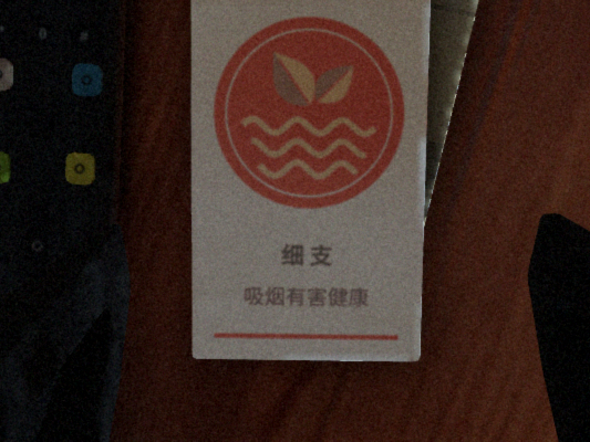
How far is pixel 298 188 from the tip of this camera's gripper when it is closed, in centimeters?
5.4

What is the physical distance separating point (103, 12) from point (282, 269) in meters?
0.081

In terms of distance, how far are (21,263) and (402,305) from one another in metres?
0.101

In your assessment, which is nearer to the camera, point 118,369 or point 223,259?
point 118,369

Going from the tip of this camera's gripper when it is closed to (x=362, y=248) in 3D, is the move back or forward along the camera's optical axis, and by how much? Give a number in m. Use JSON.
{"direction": "forward", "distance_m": 0.054}

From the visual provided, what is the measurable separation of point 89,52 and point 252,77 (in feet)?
0.162

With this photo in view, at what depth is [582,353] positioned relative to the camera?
12.0cm

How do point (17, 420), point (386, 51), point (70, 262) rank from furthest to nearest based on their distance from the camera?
point (386, 51)
point (70, 262)
point (17, 420)

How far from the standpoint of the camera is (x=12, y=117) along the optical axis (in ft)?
0.684

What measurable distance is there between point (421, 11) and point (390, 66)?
14 mm

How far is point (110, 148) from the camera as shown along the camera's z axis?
0.694 feet

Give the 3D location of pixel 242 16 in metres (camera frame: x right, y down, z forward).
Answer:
(-0.012, -0.047, 0.184)

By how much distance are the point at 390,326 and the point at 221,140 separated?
2.34 inches

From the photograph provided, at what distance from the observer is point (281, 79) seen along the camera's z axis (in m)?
0.185

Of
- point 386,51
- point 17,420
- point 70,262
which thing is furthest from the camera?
point 386,51

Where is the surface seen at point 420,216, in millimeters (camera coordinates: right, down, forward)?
(29, -1, 189)

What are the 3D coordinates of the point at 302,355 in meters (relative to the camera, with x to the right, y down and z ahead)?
(0.002, 0.032, 0.193)

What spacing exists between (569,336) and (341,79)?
8.7 centimetres

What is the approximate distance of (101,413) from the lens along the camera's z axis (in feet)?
0.399

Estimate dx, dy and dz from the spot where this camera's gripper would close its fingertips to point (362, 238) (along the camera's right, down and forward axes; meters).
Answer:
(0.010, -0.001, 0.054)

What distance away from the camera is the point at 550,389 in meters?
0.126

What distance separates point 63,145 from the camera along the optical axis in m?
0.209

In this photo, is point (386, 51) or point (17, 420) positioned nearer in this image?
point (17, 420)

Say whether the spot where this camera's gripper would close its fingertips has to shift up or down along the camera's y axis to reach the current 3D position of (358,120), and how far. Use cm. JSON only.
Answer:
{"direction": "up", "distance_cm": 2.8}

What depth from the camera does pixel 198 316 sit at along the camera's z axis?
19.2 centimetres

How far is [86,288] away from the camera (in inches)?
4.42

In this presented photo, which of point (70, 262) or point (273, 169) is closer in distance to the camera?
point (70, 262)
